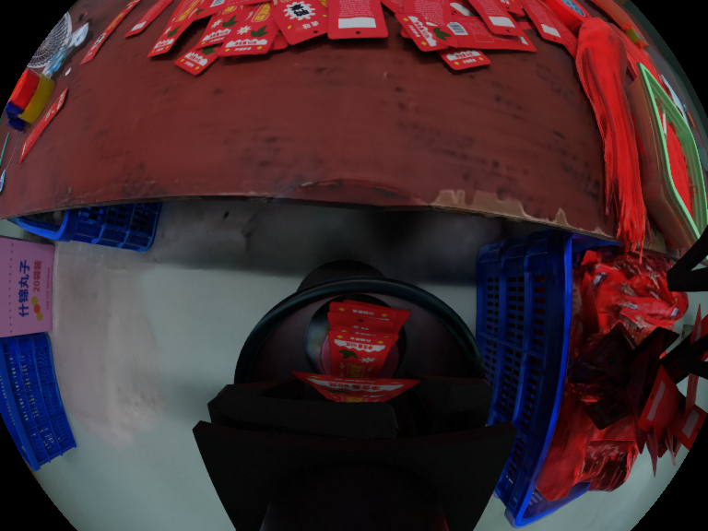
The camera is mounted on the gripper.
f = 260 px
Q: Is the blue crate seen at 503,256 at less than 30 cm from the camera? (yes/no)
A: no
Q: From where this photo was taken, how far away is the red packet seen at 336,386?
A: 14.1 cm
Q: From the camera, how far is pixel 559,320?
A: 31.7 cm
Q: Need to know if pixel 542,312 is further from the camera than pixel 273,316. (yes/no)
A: yes
